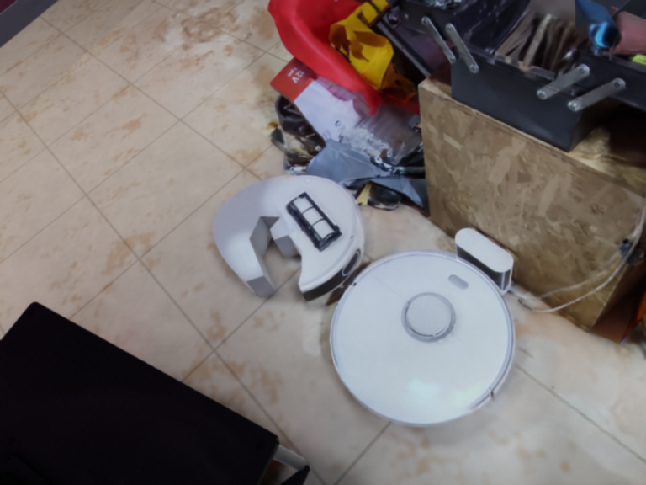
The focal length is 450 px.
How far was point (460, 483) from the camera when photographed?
0.788m

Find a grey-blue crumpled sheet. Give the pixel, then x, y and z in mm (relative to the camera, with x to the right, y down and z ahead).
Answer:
[336, 171], at (34, -187, 1198)

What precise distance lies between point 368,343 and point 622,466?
457 millimetres

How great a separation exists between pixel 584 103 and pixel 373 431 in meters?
0.659

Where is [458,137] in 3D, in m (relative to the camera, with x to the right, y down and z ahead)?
(0.228, -0.177, 0.768)

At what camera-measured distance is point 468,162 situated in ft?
2.604

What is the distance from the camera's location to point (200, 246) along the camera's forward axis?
1.249 meters

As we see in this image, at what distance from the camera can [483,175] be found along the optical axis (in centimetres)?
78.5

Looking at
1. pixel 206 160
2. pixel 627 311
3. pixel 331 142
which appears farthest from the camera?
pixel 206 160

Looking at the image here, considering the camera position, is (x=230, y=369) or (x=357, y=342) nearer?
(x=357, y=342)

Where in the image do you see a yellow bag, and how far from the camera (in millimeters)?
[368, 52], 1088 millimeters

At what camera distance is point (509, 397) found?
33.15 inches

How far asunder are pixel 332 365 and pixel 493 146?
1.778 feet

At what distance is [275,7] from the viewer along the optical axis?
1.053 metres

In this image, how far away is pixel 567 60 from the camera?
572 millimetres

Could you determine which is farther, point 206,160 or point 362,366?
point 206,160

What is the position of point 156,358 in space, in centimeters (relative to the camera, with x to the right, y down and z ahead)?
(-39.9, 27.8, 109.1)

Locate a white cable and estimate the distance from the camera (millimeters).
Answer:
(588, 294), 738 millimeters

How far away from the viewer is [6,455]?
0.684 metres

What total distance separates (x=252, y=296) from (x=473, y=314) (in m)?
0.522
